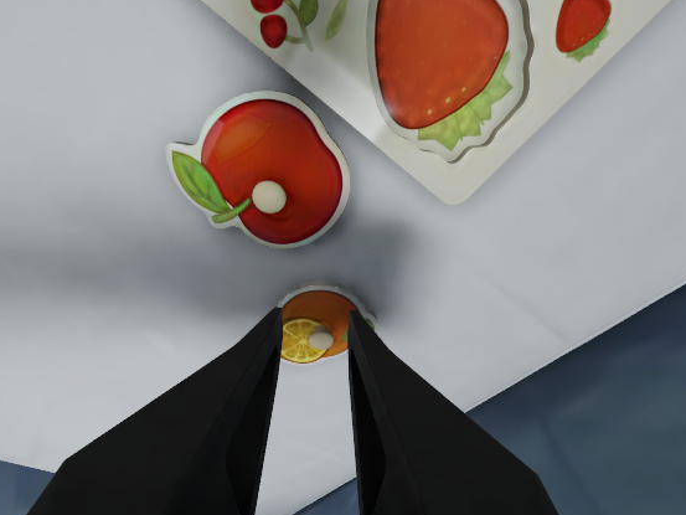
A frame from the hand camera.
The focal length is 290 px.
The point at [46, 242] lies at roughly 13 cm from the camera.
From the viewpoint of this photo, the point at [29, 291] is 14 cm away.
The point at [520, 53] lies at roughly 10 cm from the camera.
